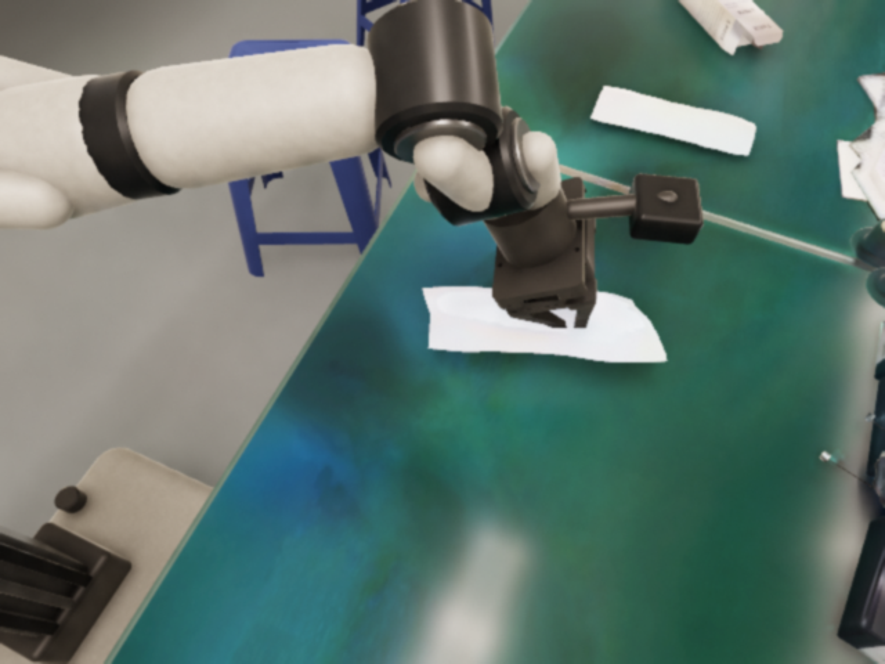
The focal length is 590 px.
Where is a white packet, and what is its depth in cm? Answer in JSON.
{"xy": [617, 112], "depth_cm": 69.0}
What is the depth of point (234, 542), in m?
0.452
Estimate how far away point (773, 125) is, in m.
0.700
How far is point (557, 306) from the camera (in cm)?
42.7
